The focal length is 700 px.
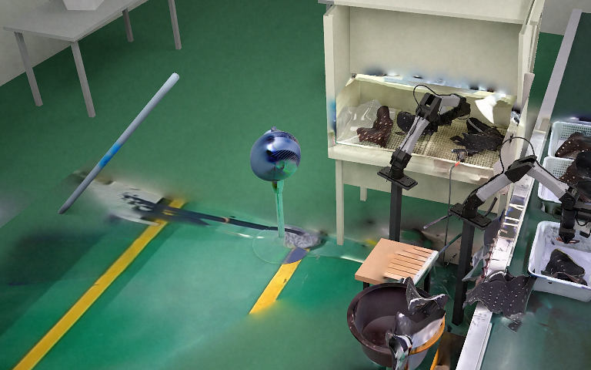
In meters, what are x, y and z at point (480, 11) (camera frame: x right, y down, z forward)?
(0.888, -0.829, 3.382)

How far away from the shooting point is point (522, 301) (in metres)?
2.980

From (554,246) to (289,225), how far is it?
1.786 metres

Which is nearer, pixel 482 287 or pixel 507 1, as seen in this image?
pixel 482 287

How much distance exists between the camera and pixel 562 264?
307.1cm

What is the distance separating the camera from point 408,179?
364.1 cm

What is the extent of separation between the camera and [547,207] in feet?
11.344

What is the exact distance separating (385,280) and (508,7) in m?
1.446

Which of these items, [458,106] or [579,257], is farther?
[458,106]

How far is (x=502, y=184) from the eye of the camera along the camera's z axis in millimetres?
3174

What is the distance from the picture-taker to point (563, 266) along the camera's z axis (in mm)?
3065

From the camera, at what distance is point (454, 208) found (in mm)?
3428

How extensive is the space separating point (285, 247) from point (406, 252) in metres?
1.006

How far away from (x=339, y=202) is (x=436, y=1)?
1.299 meters

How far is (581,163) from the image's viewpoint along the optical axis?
358.3cm

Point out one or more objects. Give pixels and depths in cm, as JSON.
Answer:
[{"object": "blue electric fan", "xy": [265, 160], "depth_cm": 380.6}]

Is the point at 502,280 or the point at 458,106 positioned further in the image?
the point at 458,106

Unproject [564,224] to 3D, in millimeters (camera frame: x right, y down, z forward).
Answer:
(1190, 175, 3118)
